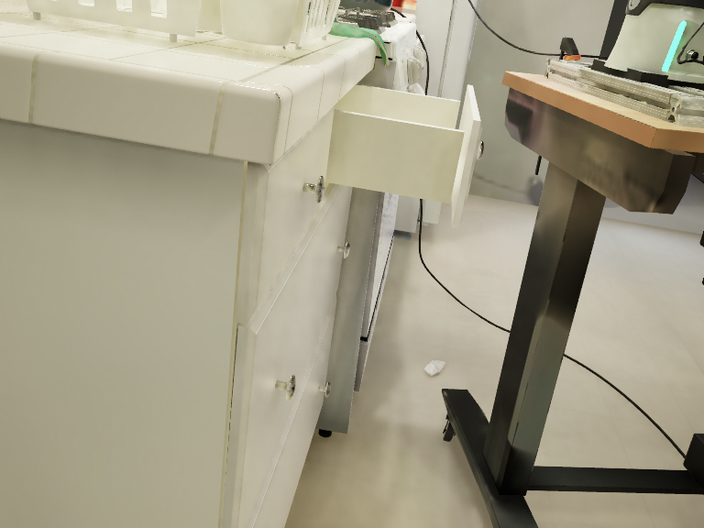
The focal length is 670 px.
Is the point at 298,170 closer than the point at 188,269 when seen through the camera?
No

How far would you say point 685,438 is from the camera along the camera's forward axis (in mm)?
1817

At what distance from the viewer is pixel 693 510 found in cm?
154.8

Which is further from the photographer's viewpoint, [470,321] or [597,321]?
[597,321]

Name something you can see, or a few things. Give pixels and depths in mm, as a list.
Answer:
- green towel (354, 30): 1137 mm
- counter drawer (370, 140): 948 mm

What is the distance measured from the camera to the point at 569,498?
5.005 feet

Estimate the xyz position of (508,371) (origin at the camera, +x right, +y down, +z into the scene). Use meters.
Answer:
(0.315, 0.217, 1.354)

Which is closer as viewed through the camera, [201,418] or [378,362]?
[201,418]

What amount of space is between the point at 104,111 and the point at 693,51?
910 mm

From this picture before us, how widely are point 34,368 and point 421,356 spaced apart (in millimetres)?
1479

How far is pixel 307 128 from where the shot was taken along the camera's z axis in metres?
0.65

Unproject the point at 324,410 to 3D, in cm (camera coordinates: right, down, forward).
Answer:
(-6.4, 33.7, 154.5)

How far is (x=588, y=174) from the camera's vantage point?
41.45 inches

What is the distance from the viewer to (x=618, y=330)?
2399 millimetres

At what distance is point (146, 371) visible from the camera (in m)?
0.64

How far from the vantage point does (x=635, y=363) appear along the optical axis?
218.3 centimetres

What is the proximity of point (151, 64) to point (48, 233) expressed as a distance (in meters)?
0.18

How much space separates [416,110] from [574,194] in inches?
12.47
